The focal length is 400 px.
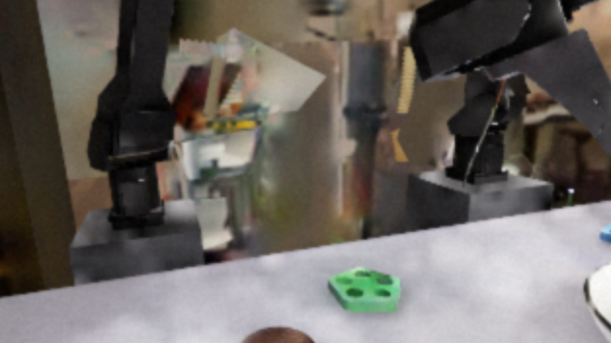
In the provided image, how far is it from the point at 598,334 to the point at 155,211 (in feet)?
1.335

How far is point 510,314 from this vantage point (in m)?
0.274

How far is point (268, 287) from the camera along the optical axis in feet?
0.999

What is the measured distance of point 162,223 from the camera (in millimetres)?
453

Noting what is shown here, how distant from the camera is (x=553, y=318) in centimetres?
27.1

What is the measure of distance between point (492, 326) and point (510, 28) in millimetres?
193

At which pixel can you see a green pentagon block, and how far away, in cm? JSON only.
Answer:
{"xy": [360, 287], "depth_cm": 29.0}

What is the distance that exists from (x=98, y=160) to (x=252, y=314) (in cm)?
27.3

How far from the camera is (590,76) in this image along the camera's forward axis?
0.147 meters

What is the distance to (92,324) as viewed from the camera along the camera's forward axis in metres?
0.250

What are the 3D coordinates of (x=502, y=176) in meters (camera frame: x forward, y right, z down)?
(0.628, 0.279, 0.012)

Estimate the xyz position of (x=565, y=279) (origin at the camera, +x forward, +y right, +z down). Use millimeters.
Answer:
(323, 189, 84)

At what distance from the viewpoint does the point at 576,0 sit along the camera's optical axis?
0.510 feet

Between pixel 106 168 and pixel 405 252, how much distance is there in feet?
1.054

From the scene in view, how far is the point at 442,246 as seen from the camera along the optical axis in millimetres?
385
